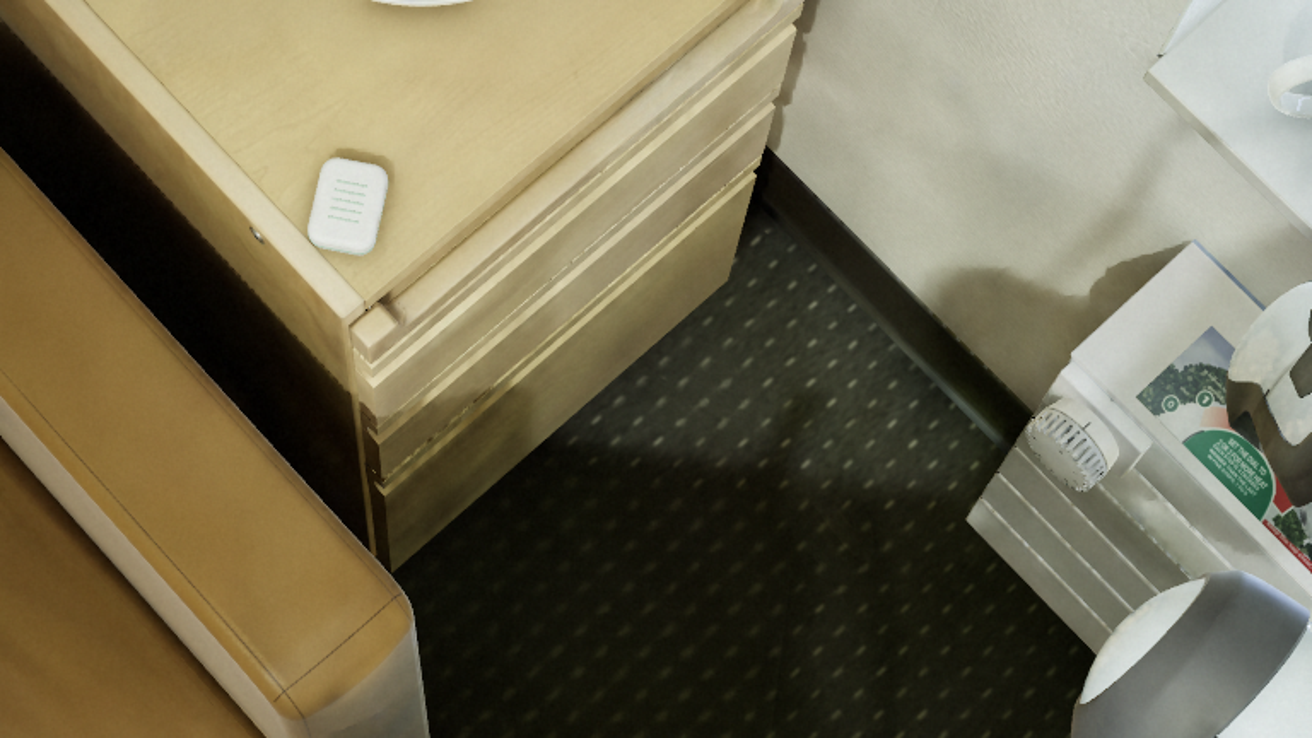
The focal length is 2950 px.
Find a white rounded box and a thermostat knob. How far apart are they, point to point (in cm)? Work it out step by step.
White rounded box: at (356, 228), depth: about 182.0 cm
Thermostat knob: at (1078, 465), depth: about 197.1 cm
Offset in the image plane: about 49.1 cm
Depth offset = 197.1 - 182.0 = 15.1 cm
Total distance = sqrt(offset in the image plane^2 + depth offset^2) = sqrt(49.1^2 + 15.1^2) = 51.4 cm
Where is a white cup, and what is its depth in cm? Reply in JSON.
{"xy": [1294, 72], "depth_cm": 176.3}
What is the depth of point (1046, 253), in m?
2.219
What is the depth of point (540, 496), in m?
2.535
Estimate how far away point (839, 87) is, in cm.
231.1
